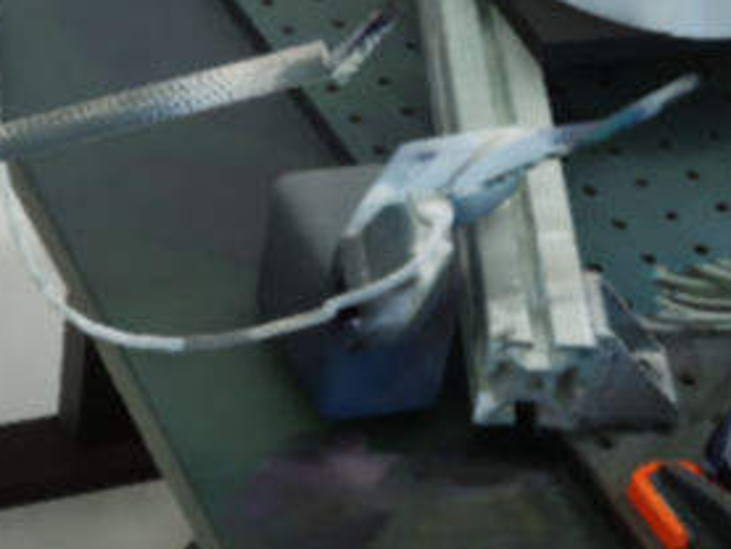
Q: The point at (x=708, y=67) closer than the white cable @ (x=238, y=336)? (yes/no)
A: no
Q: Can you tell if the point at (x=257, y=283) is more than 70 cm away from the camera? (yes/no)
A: yes
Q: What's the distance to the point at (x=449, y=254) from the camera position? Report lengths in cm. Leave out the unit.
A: 85.4
